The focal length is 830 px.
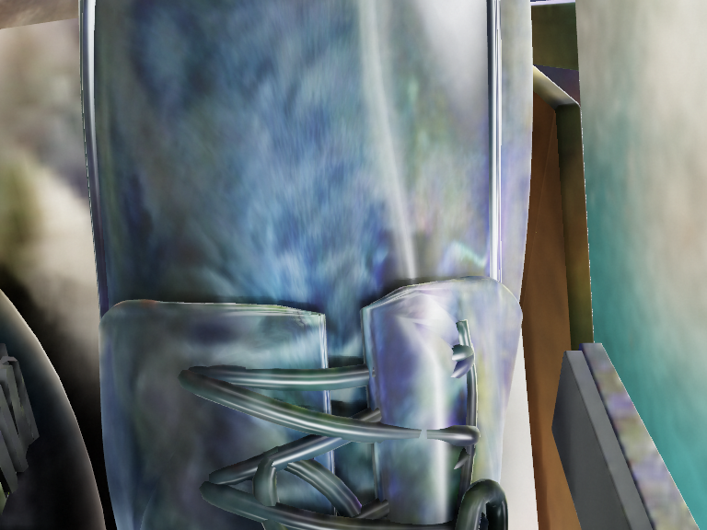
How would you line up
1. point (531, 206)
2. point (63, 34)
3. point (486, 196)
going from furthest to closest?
point (531, 206), point (63, 34), point (486, 196)

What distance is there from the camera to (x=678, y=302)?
15.12 inches

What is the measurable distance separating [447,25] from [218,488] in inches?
3.67

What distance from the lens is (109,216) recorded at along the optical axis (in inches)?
5.99

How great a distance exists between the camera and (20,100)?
19.4cm

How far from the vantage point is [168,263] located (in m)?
0.14

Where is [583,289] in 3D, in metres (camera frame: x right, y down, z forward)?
(0.056, 0.006, 0.200)

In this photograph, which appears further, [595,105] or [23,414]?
[595,105]

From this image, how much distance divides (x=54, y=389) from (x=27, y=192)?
48 mm

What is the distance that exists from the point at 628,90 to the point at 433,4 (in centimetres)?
27.6

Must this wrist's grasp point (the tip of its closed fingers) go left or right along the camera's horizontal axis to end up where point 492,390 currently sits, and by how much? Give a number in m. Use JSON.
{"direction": "right", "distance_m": 0.037}

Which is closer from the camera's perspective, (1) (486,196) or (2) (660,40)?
(1) (486,196)

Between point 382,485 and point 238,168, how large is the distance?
57 mm

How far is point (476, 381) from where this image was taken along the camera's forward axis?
14.2cm

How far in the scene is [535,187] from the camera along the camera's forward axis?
0.21 metres

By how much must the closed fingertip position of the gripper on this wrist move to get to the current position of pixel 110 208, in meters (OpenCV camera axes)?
(-0.034, -0.033, 0.000)

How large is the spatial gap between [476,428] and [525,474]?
109 mm

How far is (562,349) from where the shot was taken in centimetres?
21.2

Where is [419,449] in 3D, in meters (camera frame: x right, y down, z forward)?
(0.010, 0.029, 0.130)

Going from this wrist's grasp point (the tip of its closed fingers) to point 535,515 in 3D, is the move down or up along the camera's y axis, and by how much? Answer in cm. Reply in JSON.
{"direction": "down", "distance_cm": 5.1}

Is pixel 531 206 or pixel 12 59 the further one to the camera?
pixel 531 206

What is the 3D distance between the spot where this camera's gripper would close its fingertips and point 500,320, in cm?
4.6

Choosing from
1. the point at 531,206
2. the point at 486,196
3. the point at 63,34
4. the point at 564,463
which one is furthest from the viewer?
the point at 531,206

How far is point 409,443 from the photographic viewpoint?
12.9 centimetres

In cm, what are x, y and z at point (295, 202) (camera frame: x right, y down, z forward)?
(-1.0, -1.0, 13.9)

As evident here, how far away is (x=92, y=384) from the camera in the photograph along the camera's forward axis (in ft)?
0.71
